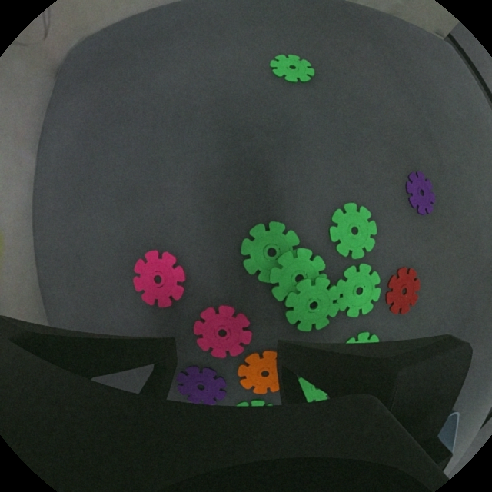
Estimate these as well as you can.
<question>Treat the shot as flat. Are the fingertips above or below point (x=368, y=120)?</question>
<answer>below</answer>
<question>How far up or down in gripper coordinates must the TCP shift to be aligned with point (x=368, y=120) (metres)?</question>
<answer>up 0.138 m</answer>
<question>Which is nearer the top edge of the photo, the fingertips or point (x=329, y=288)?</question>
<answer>point (x=329, y=288)</answer>
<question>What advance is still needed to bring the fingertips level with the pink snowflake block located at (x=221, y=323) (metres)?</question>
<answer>about 0.022 m</answer>
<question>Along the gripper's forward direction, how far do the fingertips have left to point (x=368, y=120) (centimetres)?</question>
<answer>about 2.4 cm</answer>
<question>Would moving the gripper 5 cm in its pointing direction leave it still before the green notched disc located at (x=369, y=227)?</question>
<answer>nope</answer>
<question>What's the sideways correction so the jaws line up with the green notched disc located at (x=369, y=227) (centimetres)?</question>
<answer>right 8.2 cm</answer>
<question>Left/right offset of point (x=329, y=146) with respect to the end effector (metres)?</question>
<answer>right 0.061 m</answer>
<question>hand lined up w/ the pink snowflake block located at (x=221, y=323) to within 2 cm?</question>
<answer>yep</answer>
